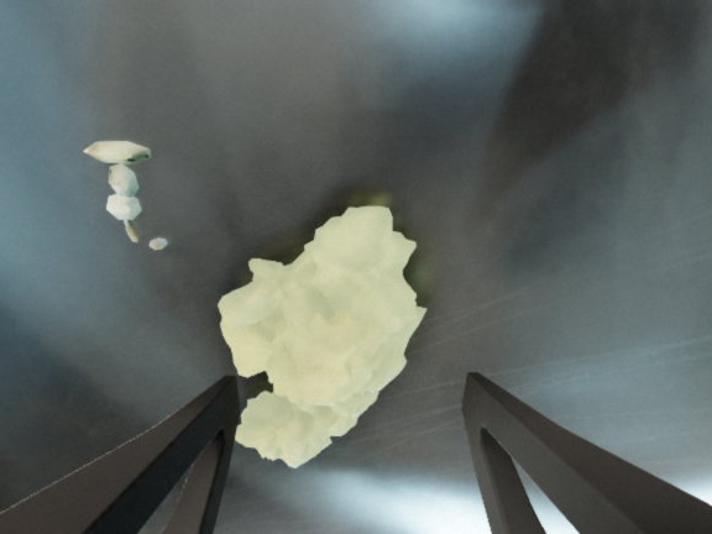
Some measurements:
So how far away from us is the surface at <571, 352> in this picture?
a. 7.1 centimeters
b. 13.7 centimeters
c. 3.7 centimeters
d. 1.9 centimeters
b
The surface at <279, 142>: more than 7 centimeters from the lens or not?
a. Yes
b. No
a
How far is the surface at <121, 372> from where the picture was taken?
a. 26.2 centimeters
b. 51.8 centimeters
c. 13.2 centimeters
c
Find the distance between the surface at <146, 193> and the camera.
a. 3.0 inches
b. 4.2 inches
b
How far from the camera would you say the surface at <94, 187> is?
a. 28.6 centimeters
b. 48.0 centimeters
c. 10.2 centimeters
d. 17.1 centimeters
c
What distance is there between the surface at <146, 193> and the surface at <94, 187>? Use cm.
1.3 centimeters
